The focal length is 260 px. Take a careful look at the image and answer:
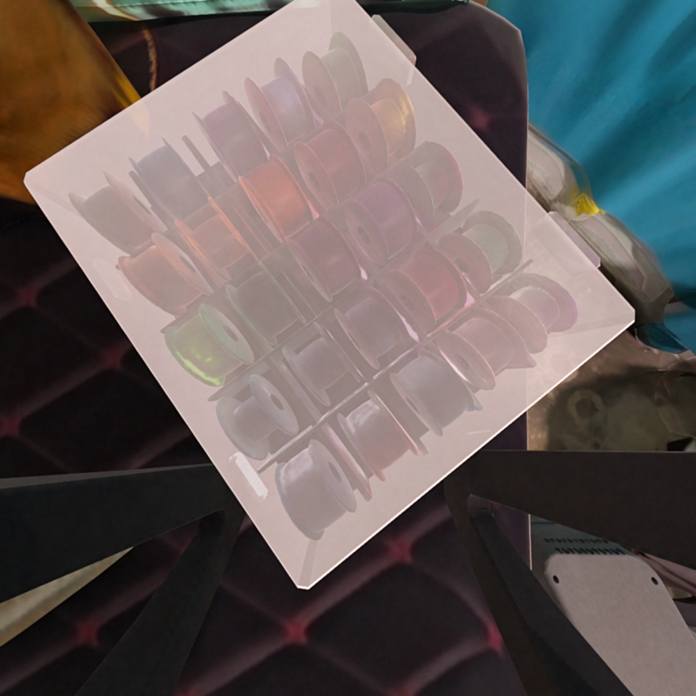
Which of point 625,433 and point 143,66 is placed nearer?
point 143,66

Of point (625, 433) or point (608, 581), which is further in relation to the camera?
point (625, 433)

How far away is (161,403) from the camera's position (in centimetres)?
11.0

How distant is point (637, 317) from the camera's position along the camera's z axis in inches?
35.43

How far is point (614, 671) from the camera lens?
1.345 ft

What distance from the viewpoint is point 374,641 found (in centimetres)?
10.0

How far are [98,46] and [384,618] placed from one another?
0.241 metres

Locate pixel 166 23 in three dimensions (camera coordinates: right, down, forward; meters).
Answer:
(-0.091, -0.162, 0.130)

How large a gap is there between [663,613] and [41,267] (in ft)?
2.983

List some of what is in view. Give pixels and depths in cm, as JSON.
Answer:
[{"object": "translucent plastic organizer box", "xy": [270, 192], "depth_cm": 6.3}]

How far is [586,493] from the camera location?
1.31 inches

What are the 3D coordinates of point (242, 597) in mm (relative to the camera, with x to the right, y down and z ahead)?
(-41, 98, 102)

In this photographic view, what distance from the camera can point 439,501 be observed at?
105 millimetres

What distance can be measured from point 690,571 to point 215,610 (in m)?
0.947

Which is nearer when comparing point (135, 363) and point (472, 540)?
point (472, 540)

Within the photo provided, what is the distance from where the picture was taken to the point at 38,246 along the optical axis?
0.118 m

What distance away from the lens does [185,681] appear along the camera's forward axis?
3.89 inches

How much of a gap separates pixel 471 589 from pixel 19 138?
0.234 metres
